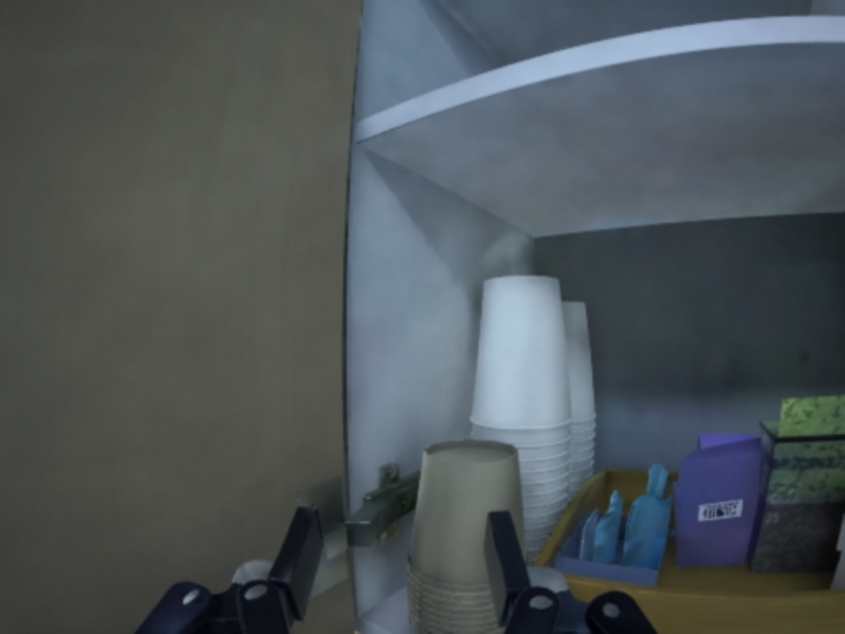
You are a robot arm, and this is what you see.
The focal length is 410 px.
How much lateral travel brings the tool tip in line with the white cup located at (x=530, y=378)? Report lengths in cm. 7.9 right
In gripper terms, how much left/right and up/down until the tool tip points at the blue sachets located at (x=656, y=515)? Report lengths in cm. 16.4 right / 8.0 down
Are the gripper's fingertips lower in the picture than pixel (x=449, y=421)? yes
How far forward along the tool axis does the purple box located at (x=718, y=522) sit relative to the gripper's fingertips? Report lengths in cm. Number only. 5.5
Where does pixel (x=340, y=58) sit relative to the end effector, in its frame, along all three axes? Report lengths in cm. 4.1 left / 20.0 up / 12.0 forward
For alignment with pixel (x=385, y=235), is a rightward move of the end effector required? no
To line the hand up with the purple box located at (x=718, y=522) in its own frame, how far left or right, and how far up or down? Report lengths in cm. 21.2 right / 8.4 down
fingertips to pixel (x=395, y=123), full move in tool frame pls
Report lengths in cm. 0.8 left / 15.7 up / 11.4 forward
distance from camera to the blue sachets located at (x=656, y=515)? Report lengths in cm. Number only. 22.7
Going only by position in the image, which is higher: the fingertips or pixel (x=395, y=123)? pixel (x=395, y=123)
